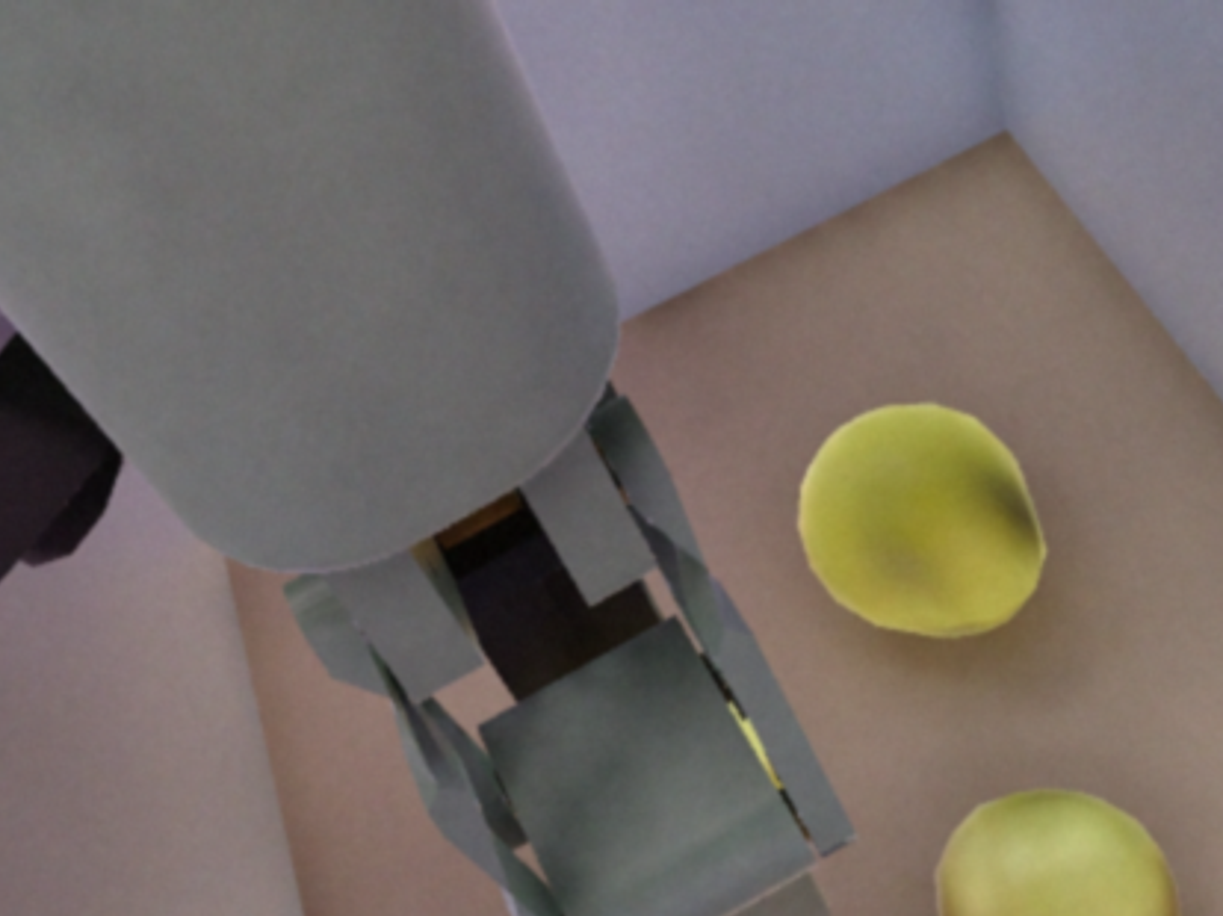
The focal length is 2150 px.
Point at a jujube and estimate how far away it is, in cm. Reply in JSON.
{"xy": [914, 545], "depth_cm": 32.3}
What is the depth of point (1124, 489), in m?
0.356
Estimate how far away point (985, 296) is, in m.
0.389
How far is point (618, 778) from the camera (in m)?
0.212
